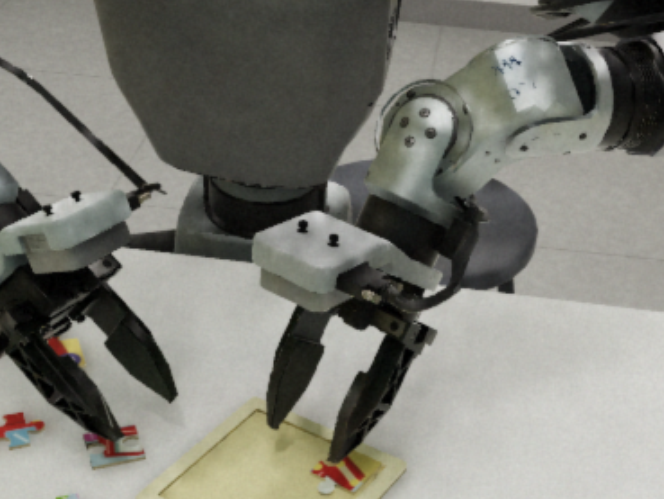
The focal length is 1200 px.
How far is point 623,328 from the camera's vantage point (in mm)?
806

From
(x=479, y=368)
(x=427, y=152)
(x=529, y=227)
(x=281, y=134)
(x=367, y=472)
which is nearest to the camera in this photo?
(x=427, y=152)

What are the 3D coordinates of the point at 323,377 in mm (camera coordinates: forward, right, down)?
(750, -6, 80)

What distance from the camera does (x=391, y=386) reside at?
25.01 inches

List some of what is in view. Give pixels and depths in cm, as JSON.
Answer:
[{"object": "fire truck puzzle board", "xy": [258, 490], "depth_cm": 65.5}]

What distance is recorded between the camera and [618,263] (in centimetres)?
233.0

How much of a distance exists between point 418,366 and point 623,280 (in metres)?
1.599

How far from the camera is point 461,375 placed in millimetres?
755

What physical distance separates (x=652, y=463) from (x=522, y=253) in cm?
76.3

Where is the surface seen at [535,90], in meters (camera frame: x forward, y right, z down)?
(0.604, 0.103, -0.080)

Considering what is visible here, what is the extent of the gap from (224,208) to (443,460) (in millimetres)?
314

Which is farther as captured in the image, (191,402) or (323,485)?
(191,402)

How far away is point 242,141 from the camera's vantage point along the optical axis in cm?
83.4

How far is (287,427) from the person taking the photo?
2.303 ft

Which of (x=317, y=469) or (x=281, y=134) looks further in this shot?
(x=281, y=134)

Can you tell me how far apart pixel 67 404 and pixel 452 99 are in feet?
0.867

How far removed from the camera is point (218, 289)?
83.3 cm

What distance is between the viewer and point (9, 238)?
0.633 metres
